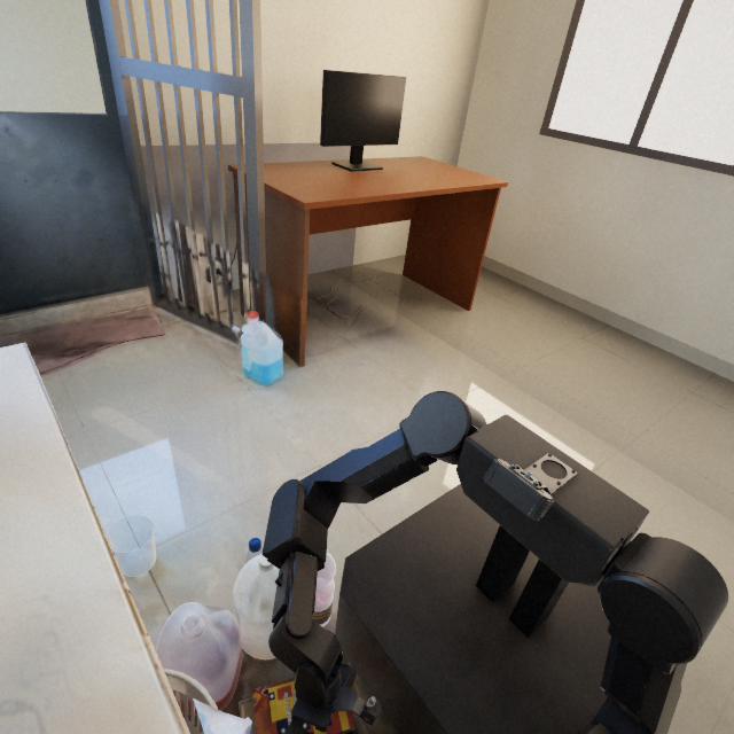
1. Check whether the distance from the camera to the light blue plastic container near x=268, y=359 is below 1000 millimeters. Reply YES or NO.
NO
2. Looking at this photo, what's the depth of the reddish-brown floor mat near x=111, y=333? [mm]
Approx. 2241 millimeters
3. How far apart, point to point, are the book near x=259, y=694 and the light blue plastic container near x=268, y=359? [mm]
Approx. 1232 millimeters
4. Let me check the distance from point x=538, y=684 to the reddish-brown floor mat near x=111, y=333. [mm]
Approx. 2187 millimeters
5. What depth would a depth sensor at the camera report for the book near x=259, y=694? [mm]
Approx. 1012 millimeters
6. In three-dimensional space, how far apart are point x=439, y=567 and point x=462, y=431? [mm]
Approx. 469 millimeters
